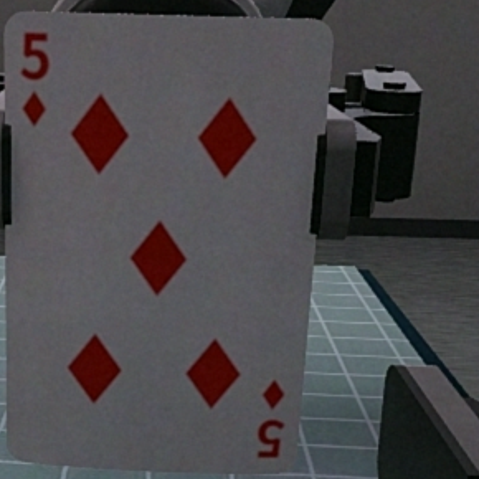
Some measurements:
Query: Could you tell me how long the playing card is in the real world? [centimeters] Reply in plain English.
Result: Probably 8.5 cm.
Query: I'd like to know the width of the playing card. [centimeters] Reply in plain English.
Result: About 5.6 cm across.
